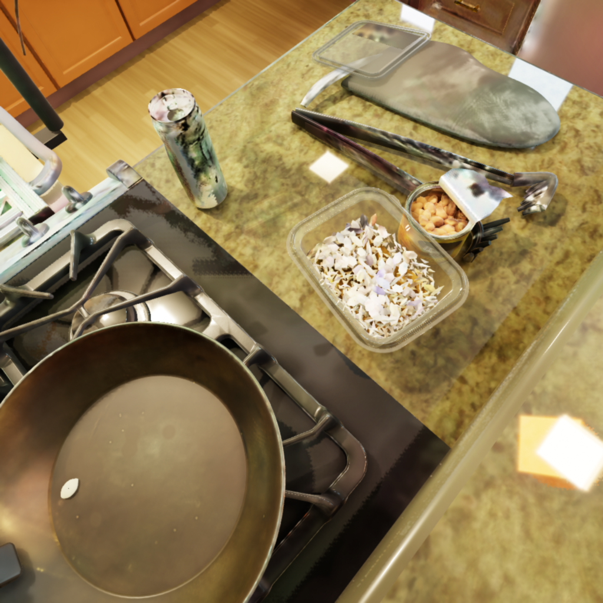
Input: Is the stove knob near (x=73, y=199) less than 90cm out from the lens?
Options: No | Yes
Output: Yes
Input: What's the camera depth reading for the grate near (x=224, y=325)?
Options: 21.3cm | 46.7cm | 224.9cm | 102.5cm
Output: 46.7cm
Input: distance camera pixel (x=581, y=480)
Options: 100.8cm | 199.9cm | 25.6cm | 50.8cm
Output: 25.6cm
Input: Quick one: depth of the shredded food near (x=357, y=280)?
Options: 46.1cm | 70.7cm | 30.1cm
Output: 46.1cm
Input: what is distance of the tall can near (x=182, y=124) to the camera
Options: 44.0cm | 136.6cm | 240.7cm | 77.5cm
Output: 44.0cm
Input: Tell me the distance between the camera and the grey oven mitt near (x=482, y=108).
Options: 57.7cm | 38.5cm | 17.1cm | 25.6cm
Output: 57.7cm
